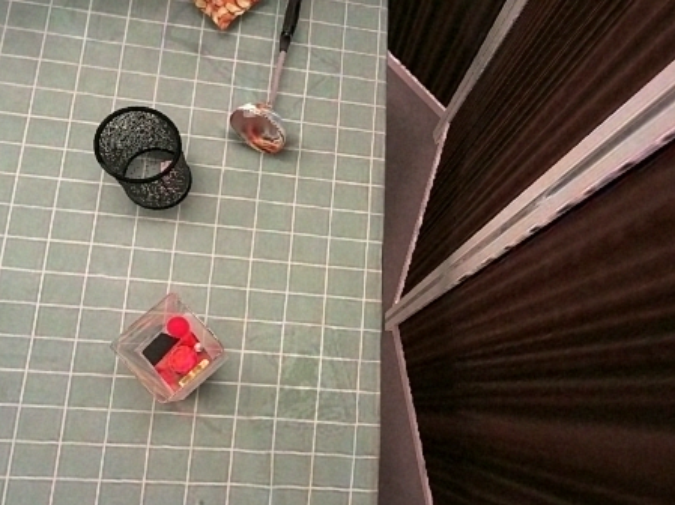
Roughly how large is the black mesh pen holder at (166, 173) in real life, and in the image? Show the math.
Real span ≈ 12.5 cm
Edges: (109, 114), (184, 197)
Apparent span = √((184 - 109)² + (197 - 114)²) = 112 px
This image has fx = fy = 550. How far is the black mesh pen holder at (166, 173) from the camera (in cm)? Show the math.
Distance = focal length · real span / apparent span = 550 · 12.5 / 112 = 61.4 cm
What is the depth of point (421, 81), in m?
1.47
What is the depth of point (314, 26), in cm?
76.3
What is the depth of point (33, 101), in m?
0.68
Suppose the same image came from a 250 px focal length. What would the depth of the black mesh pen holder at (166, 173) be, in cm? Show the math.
Distance = focal length · real span / apparent span = 250 · 12.5 / 112 = 27.9 cm
